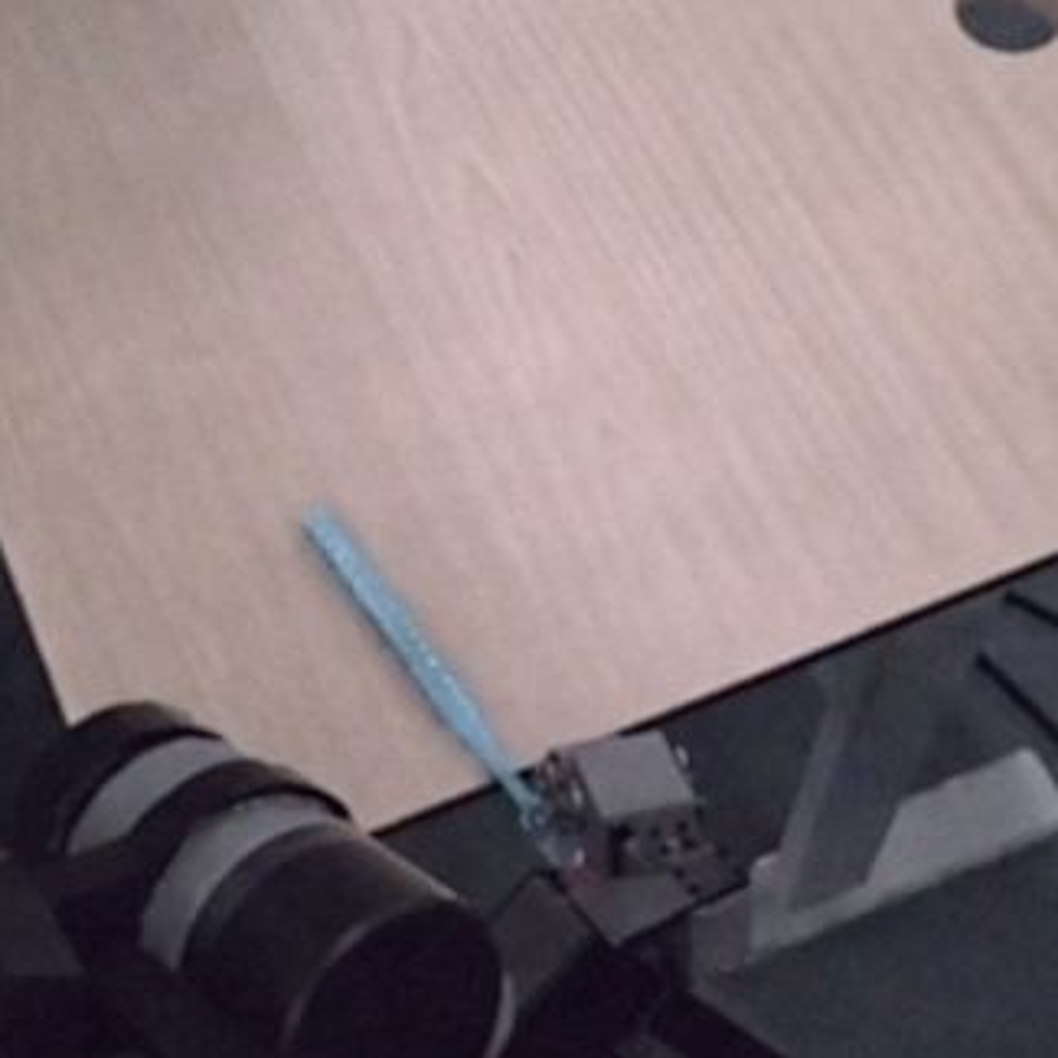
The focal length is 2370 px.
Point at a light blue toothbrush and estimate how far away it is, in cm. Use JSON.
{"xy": [432, 684], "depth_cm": 94.5}
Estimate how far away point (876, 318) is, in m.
1.02
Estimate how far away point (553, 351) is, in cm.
102.1
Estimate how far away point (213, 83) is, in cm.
110.2
